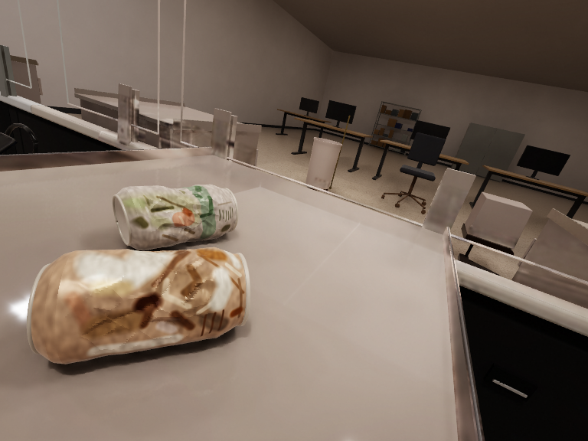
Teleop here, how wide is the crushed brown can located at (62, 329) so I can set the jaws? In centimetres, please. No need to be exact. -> Something like 6 centimeters.
